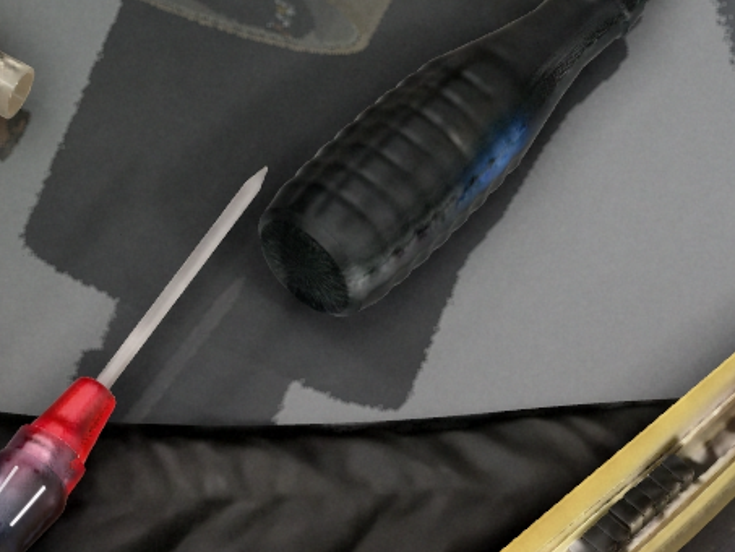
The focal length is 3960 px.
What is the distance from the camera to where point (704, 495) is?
24.48 inches

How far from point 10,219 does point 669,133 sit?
112 mm

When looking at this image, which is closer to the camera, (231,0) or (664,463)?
(664,463)

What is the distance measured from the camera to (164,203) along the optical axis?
2.130 ft

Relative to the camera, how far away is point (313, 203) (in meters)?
0.625

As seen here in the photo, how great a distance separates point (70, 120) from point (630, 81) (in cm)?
9.5

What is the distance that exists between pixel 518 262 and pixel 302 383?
0.141 feet

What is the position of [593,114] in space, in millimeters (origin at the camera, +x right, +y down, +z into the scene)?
(38, -27, 667)

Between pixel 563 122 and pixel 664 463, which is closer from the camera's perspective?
pixel 664 463

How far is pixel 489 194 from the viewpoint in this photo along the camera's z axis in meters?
0.648

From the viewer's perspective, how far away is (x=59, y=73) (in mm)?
658

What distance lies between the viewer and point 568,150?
0.663 meters

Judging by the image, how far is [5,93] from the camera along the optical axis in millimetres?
642

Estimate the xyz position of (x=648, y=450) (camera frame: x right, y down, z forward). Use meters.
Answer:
(0.044, 0.028, 0.625)

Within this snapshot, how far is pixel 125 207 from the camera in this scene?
0.648 metres

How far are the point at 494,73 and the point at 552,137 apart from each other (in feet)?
0.079
